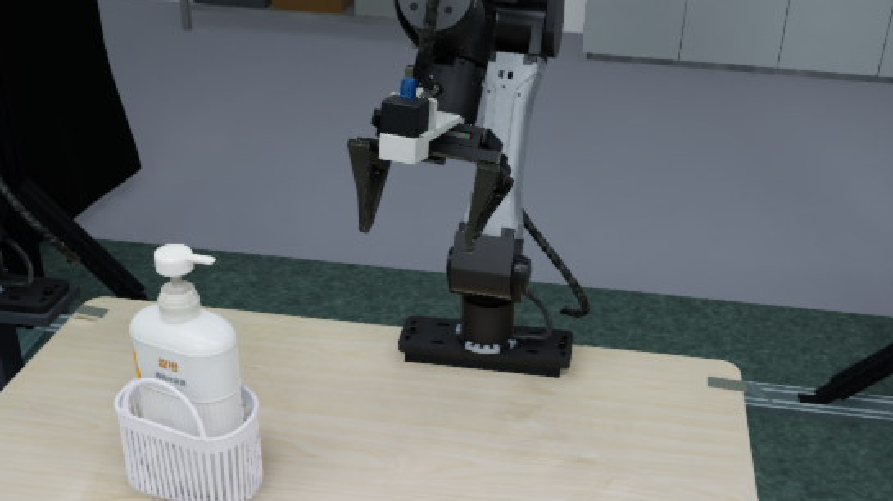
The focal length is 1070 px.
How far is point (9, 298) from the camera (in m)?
1.27
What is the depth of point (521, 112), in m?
1.13
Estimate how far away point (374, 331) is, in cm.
128.6
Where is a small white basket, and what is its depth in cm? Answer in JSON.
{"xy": [145, 482], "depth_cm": 102.2}
